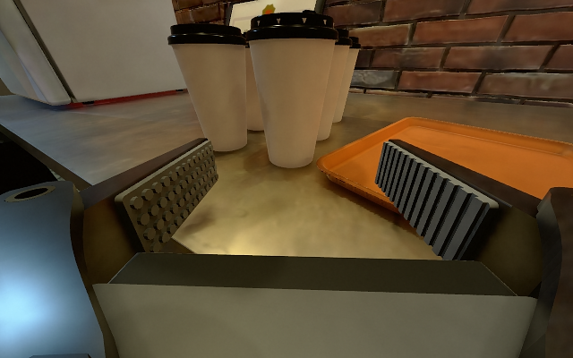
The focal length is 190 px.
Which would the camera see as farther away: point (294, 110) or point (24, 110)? point (24, 110)
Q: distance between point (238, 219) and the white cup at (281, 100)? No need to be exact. about 12 centimetres
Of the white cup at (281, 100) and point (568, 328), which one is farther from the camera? the white cup at (281, 100)
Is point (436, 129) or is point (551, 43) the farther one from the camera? point (551, 43)
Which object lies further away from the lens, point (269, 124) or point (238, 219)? point (269, 124)
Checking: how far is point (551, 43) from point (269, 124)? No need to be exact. about 85 centimetres
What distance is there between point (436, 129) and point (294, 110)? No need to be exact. about 31 centimetres
